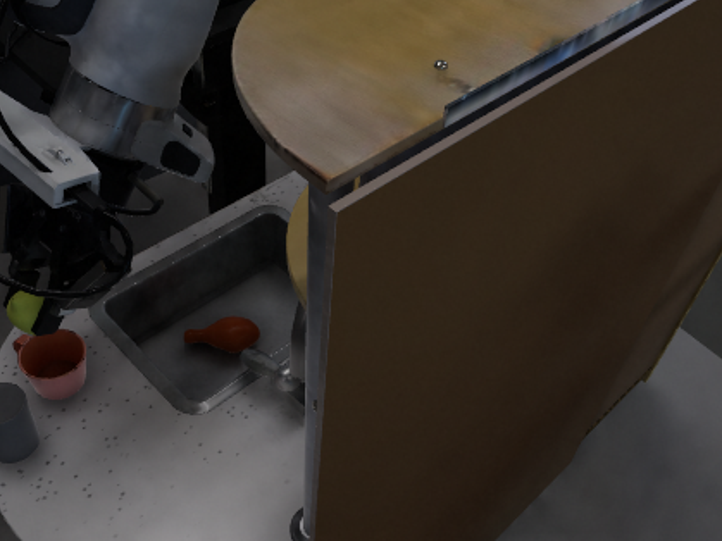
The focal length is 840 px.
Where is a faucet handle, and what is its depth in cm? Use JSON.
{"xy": [285, 378], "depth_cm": 75.5}
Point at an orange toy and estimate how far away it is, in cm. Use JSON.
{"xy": [221, 335], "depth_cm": 89.2}
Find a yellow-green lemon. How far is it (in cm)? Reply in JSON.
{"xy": [24, 314], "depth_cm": 70.2}
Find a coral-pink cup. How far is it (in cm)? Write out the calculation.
Position in the image: (62, 348)
Edge pixels: (20, 370), (85, 360)
Apparent size = √((85 − 20)² + (370 − 360)²) = 66 px
Actual size ≈ 5.9 cm
Distance from the camera = focal length × actual size / apparent size = 840 × 5.9 / 66 = 75.1 cm
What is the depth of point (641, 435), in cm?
149.9
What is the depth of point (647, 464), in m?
1.459
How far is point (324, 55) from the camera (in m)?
0.456
